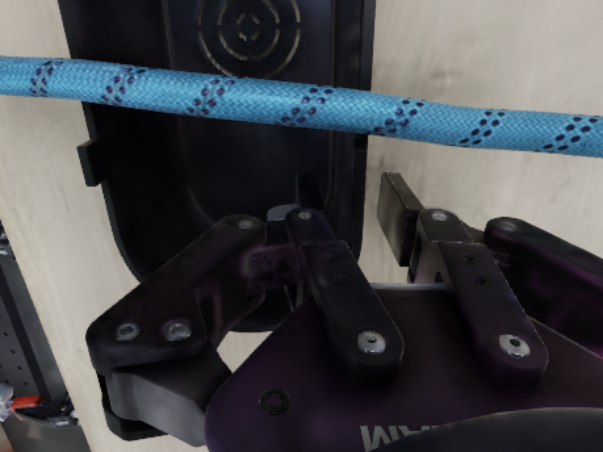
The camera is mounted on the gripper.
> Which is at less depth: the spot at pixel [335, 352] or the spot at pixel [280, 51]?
The spot at pixel [335, 352], it seems.
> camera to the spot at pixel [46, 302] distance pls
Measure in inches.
Close to 10.2 inches.
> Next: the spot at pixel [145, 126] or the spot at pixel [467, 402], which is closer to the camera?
That would be the spot at pixel [467, 402].
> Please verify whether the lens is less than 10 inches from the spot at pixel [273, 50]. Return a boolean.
true
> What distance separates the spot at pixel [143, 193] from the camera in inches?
That's 6.7 inches.
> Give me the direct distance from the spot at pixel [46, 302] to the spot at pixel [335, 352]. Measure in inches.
Straight line: 9.8 inches.
